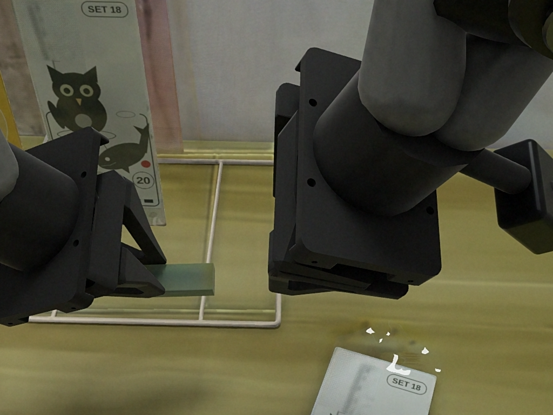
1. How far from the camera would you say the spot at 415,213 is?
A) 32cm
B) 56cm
A)
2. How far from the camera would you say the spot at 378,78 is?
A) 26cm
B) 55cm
A)
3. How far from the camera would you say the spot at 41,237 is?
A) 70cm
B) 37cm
B)
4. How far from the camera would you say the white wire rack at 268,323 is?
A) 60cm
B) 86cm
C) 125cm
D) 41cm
A)
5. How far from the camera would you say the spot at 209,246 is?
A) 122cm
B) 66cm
B)
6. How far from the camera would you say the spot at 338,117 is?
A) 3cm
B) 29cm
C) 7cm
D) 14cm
B)
